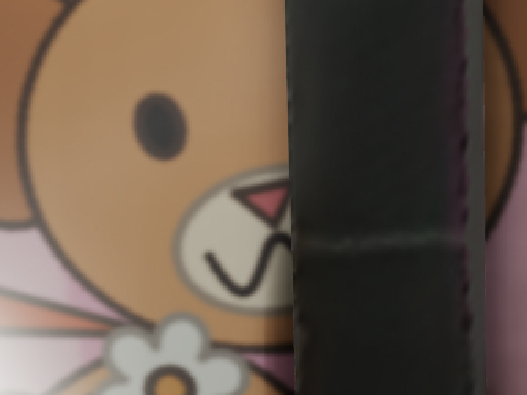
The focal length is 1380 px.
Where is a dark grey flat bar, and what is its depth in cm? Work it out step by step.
Position in the image: (417, 216)
Opposite edges: (288, 150), (484, 148)
Size in the image = sqrt((484 - 288)^2 + (150 - 148)^2) = 196 px
True size ≈ 2.0 cm
Depth = focal length * true size / size in the image = 1380 * 2.0 / 196 = 14.1 cm
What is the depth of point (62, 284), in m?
0.144
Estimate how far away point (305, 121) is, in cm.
13.7
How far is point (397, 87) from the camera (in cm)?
13.7
